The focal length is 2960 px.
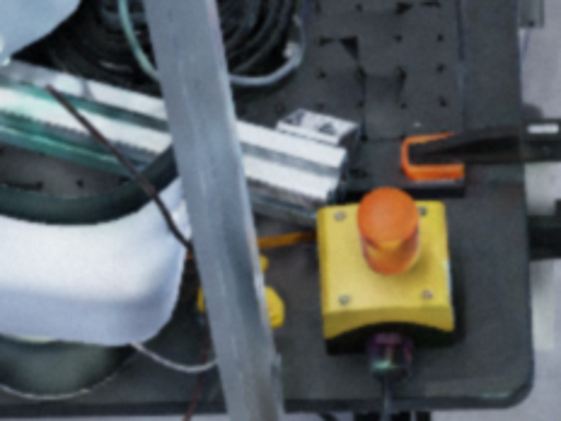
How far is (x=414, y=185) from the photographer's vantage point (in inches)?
71.88

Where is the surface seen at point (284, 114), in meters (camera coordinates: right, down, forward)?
(0.002, -0.060, 1.861)

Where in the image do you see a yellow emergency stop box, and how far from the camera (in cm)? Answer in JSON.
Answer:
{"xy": [390, 289], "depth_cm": 173.7}

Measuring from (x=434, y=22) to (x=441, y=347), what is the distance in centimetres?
23.3

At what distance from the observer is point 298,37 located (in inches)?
73.98

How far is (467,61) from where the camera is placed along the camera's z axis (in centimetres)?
188.8

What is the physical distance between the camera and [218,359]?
5.454 feet

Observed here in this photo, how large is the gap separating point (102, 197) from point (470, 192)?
0.264m

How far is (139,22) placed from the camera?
1.866 meters

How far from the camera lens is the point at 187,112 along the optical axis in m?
1.453

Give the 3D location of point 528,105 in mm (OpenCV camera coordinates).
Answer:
(232, -99, 2768)

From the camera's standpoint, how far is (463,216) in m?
1.826

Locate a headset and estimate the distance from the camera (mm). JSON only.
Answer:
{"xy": [20, 286], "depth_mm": 1679}

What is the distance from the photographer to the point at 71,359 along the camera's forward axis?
174.6cm
